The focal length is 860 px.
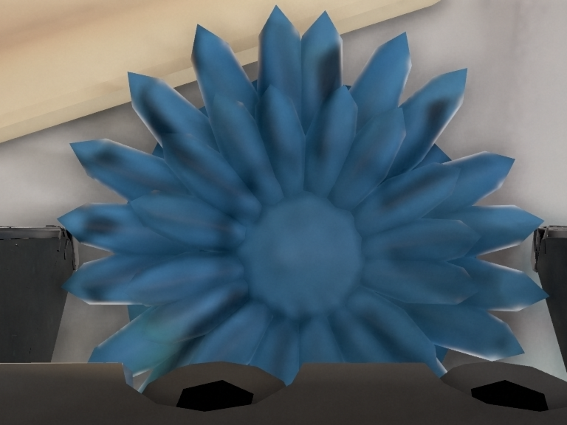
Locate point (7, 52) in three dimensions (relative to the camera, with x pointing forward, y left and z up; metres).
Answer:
(0.110, 0.035, 0.020)

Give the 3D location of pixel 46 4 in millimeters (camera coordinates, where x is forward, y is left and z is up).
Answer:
(111, 31, 27)

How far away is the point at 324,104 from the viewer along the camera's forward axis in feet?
0.331

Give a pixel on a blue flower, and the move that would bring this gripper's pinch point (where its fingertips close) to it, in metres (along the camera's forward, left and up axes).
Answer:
[276, 203], offset (-0.010, 0.004, 0.005)

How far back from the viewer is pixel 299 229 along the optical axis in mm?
99

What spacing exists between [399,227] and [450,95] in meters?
0.017

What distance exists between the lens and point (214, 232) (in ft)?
0.326

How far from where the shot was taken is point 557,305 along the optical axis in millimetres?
101

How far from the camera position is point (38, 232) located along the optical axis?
0.319ft

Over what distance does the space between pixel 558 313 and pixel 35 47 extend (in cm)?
7.3

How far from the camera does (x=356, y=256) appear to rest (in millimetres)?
100

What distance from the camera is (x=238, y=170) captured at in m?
0.100

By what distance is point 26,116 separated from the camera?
110 millimetres

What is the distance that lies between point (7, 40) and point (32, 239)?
3.1 cm

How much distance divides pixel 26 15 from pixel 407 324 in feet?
0.203
